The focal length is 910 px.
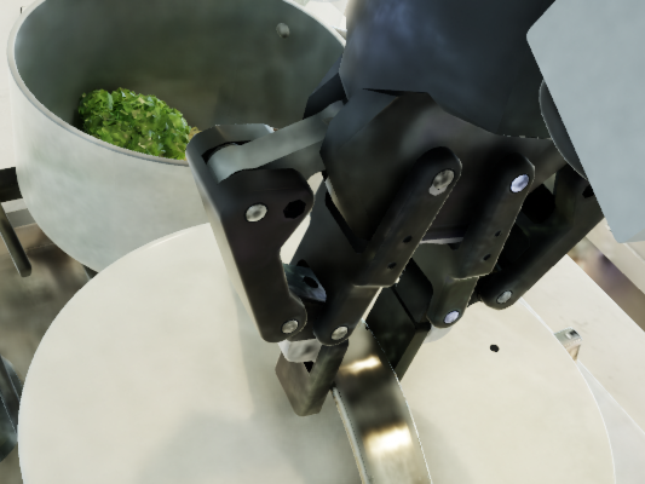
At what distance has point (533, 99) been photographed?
19.2 cm

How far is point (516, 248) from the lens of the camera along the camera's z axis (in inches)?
11.45

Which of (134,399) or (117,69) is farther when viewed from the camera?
(117,69)

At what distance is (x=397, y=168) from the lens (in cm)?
22.4

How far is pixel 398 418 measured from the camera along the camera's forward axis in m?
0.281

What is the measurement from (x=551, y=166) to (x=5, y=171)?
1.410 feet

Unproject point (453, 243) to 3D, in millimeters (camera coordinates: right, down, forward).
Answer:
(38, 1, 262)

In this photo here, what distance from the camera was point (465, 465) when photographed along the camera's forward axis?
301 mm

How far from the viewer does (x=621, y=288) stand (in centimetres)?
202.8

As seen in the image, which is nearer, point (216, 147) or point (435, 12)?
point (435, 12)

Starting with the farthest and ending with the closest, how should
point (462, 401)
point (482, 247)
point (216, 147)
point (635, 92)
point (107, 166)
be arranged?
1. point (107, 166)
2. point (462, 401)
3. point (482, 247)
4. point (216, 147)
5. point (635, 92)

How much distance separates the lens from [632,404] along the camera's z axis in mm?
599

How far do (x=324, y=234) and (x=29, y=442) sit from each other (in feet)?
0.376

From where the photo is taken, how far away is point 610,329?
647 millimetres

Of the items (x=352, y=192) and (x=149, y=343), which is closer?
(x=352, y=192)

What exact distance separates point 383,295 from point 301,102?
337mm

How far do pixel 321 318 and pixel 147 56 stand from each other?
40.9 centimetres

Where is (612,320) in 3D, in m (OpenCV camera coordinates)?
(0.210, 0.056, 0.655)

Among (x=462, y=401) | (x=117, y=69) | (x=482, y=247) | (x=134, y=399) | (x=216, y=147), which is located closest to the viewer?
(x=216, y=147)

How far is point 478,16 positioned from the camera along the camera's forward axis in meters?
0.184

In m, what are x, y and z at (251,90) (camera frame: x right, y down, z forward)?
(-0.050, -0.106, 0.635)

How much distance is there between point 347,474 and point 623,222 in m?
0.190

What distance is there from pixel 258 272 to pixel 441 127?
0.187 feet
